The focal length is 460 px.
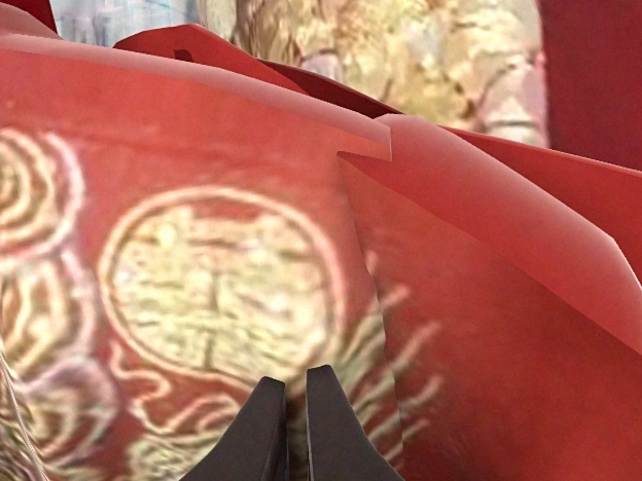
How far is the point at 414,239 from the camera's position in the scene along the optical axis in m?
0.07

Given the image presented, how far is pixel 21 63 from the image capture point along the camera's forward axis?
0.07 meters

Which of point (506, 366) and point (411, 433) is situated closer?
point (506, 366)

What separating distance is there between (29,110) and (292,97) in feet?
0.16

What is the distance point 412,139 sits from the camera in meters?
0.08

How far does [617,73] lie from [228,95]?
16.0cm

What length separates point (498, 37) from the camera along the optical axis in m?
0.14

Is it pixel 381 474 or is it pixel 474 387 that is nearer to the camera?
pixel 381 474

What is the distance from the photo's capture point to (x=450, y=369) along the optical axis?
0.259 ft

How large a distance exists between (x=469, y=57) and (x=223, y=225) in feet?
0.38

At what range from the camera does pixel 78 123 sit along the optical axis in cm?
7.2

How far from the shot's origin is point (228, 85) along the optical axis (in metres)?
0.07

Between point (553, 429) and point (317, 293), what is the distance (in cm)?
4.6

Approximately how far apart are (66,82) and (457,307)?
76mm

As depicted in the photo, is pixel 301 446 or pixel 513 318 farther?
pixel 301 446

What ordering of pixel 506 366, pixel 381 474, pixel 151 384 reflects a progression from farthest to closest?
pixel 151 384
pixel 506 366
pixel 381 474

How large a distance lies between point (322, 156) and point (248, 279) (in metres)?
0.03

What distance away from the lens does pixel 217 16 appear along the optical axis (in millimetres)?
237

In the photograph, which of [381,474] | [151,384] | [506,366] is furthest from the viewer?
[151,384]

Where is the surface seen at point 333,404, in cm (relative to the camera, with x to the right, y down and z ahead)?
(0.2, 2.5, 6.6)

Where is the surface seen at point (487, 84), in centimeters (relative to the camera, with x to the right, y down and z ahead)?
(5.9, -5.4, 14.9)

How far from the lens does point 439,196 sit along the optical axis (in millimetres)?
64

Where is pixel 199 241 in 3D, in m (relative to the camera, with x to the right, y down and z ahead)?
(-0.022, 0.000, 0.082)
